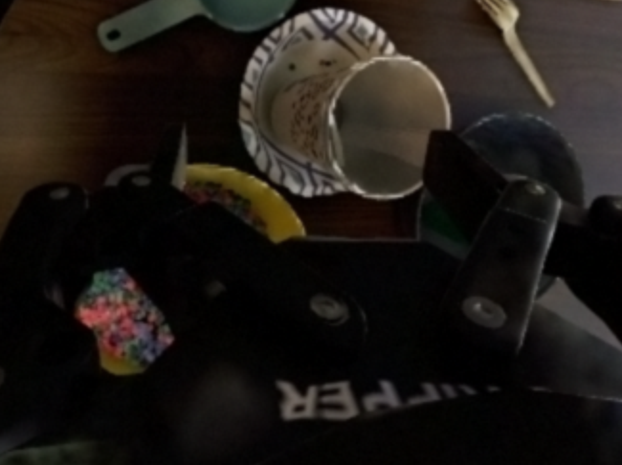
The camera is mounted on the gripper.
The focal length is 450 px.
The paper cup at x=412, y=92 lies at roughly 30.0 cm from the camera.
Between the paper cup at x=412, y=92 and pixel x=44, y=406, the distance is 28.3 cm.
Of the two, pixel x=44, y=406 and pixel x=376, y=169, the farther is pixel x=376, y=169.
Out of pixel x=552, y=144 and pixel x=167, y=87, closest to the camera is pixel x=167, y=87.
The distance from the camera to pixel x=222, y=100 is 34.0 cm.
